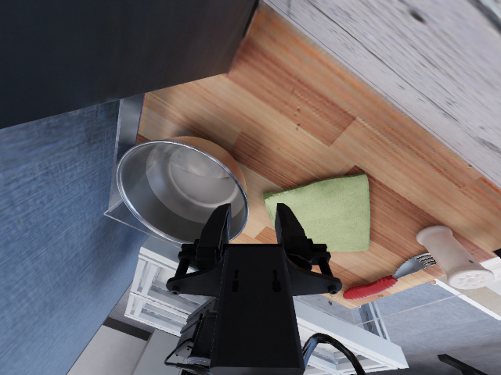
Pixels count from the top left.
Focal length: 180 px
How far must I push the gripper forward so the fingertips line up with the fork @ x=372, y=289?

0.7 centimetres

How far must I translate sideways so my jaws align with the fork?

right by 16.5 centimetres

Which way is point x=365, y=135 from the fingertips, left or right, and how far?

right by 9.5 centimetres

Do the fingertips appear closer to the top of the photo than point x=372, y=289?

yes

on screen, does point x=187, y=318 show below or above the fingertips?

below

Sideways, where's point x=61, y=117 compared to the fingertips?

left by 18.5 centimetres

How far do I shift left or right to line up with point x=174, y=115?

left by 7.3 centimetres

